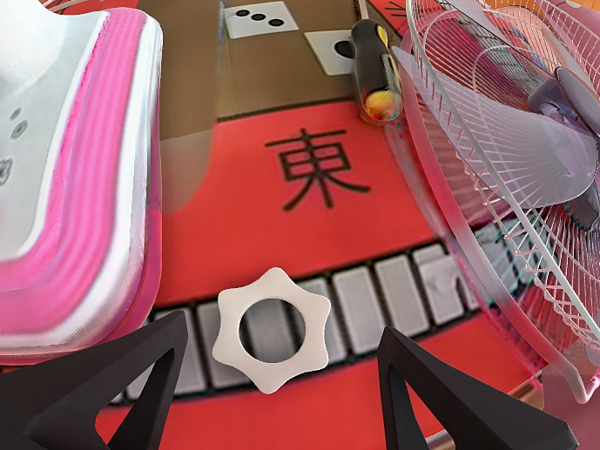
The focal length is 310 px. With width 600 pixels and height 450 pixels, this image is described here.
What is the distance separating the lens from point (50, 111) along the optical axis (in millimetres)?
127

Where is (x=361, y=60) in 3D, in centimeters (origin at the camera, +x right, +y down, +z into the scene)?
(4.3, -11.3, 19.1)

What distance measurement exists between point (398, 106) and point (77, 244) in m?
0.190

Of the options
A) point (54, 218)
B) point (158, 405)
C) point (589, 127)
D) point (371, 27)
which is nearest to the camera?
point (158, 405)

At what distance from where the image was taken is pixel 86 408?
4.6cm

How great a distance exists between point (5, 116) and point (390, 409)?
261 mm

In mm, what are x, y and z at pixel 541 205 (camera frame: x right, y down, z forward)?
(119, -9, 122)

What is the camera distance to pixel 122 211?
0.419 ft

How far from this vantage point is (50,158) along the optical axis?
0.115 m

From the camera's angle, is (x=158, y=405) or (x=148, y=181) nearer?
(x=158, y=405)

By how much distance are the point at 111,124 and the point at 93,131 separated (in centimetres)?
1.1

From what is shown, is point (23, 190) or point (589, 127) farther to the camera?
point (589, 127)

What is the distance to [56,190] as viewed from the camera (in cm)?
11.0

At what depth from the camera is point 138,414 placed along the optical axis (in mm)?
78

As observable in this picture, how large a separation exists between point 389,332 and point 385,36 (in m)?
0.220

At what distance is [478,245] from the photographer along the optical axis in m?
0.152

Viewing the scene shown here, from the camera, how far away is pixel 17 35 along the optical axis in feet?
0.403
